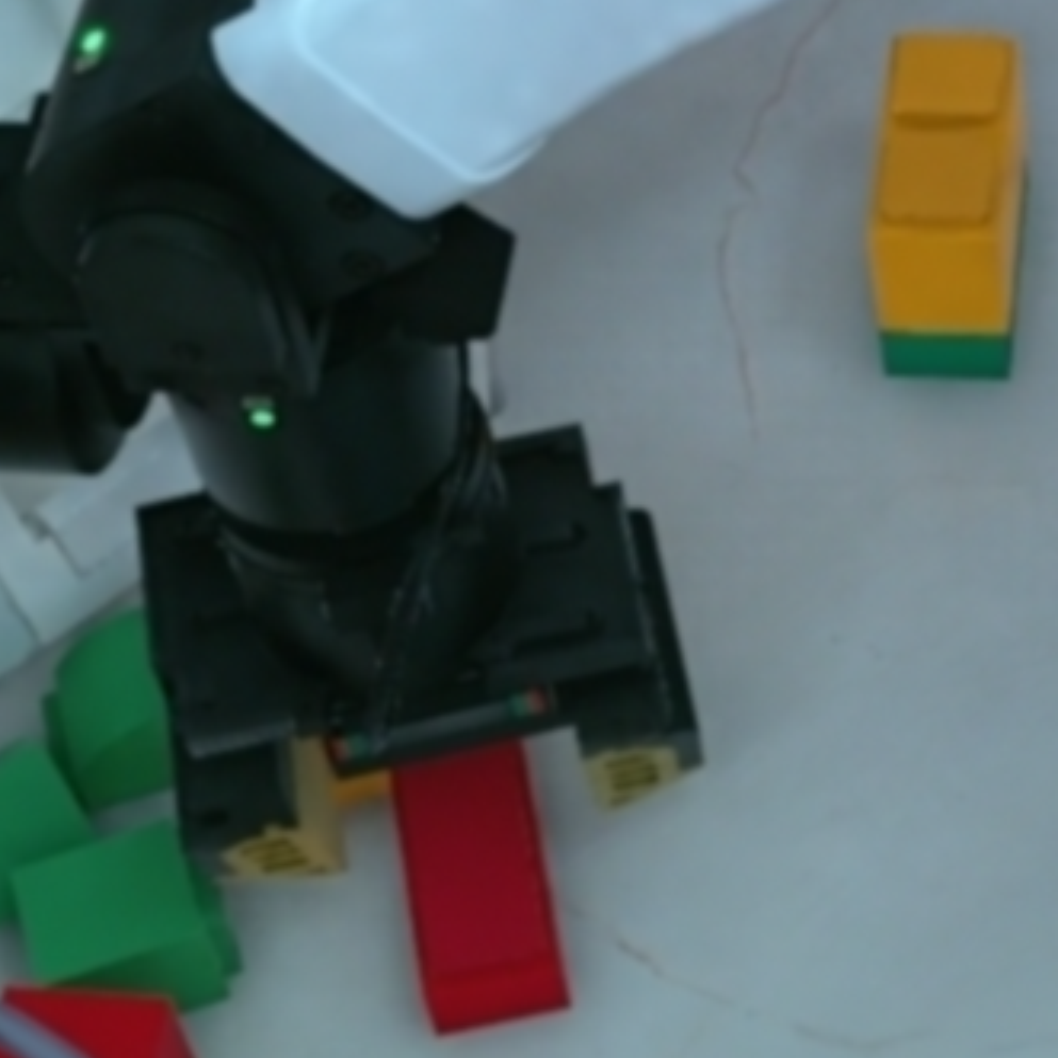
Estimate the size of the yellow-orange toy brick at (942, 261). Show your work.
True span: about 5.2 cm
Endpoints: (942, 131), (942, 332)
Apparent span = 332 - 131 = 201 px
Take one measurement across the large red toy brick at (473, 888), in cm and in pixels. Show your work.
True span: about 3.2 cm
Endpoints: (409, 900), (549, 876)
Apparent span = sqrt((549 - 409)^2 + (900 - 876)^2) = 142 px
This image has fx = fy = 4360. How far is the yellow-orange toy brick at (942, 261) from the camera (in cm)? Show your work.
Depth = focal length * true span / apparent span = 4360 * 5.2 / 201 = 112.8 cm
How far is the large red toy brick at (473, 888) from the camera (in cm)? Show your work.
Depth = focal length * true span / apparent span = 4360 * 3.2 / 142 = 98.3 cm
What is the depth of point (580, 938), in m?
1.005
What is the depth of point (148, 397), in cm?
86.1
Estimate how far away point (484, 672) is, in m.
0.890
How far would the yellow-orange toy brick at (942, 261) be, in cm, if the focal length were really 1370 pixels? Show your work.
Depth = focal length * true span / apparent span = 1370 * 5.2 / 201 = 35.4 cm
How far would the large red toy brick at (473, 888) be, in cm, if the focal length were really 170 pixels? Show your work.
Depth = focal length * true span / apparent span = 170 * 3.2 / 142 = 3.8 cm
